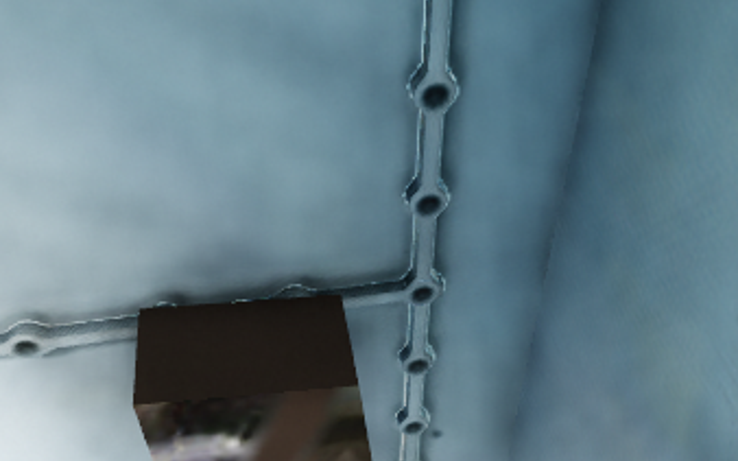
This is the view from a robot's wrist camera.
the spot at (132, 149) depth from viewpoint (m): 0.12
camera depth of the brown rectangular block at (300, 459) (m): 0.13
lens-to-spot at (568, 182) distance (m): 0.13
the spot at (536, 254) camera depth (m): 0.14
